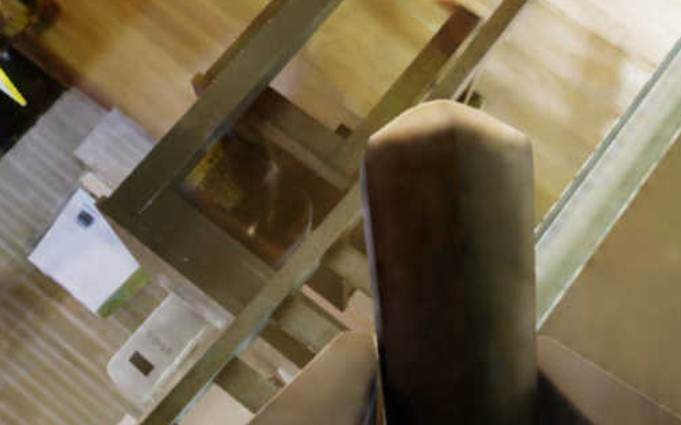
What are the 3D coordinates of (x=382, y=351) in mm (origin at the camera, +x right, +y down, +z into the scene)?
(4, 14, 92)

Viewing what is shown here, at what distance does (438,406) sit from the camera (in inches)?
3.42

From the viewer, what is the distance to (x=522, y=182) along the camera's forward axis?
0.312 feet

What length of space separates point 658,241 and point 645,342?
1.8cm

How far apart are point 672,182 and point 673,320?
0.025 meters

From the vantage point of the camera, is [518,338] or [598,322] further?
[598,322]

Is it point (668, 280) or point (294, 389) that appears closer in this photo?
point (294, 389)

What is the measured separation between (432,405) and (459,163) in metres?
0.024

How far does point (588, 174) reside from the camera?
0.172 metres

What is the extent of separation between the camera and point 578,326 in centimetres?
15.1

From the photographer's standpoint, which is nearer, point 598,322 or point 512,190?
point 512,190

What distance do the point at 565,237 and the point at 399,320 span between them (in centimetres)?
7.8

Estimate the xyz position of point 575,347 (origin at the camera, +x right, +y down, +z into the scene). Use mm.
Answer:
(39, 23, 150)

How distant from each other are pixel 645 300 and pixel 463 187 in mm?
75

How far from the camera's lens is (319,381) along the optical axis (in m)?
0.089

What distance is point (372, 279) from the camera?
98 mm

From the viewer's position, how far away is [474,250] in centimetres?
9.0

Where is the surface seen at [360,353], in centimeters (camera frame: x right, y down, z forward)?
(0.2, 1.5, 9.8)

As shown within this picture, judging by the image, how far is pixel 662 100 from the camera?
0.170 m

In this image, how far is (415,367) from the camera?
0.291 feet

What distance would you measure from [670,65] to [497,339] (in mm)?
110
